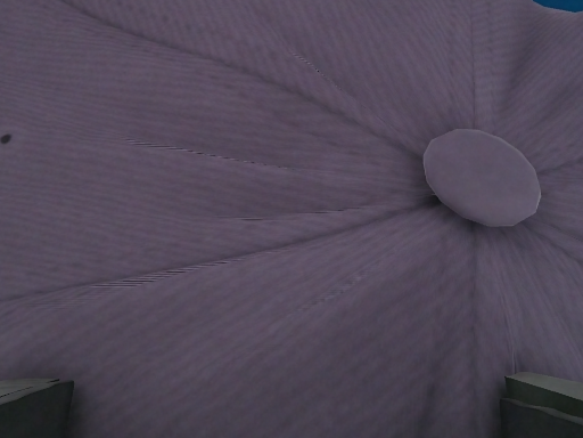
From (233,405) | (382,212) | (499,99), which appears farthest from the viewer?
(499,99)

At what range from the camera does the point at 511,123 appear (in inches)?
4.73

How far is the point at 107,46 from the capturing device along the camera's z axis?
12.8 cm

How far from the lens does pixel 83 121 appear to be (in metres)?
0.12

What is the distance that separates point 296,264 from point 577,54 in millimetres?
76

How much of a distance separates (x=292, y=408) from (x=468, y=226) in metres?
0.03

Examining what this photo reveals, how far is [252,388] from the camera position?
80 millimetres

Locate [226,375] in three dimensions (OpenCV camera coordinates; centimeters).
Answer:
(-0.6, 1.4, 8.2)

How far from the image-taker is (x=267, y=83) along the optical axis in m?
0.12

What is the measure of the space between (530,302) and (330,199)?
24 millimetres

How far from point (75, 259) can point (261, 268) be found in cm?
2.0

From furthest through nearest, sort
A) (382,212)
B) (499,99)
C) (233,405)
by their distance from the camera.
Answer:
(499,99), (382,212), (233,405)

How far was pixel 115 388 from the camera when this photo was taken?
8.3 centimetres

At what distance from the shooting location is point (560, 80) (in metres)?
0.14

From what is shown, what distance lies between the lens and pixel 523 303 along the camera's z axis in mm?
96

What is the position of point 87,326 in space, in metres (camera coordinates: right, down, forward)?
(-0.019, 0.010, 0.086)

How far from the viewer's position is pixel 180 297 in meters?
0.09

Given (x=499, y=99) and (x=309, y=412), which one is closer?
(x=309, y=412)

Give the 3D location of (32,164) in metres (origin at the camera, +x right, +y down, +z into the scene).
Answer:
(-0.030, -0.006, 0.109)

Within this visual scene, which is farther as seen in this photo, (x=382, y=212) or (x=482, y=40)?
(x=482, y=40)

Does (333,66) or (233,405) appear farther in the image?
(333,66)
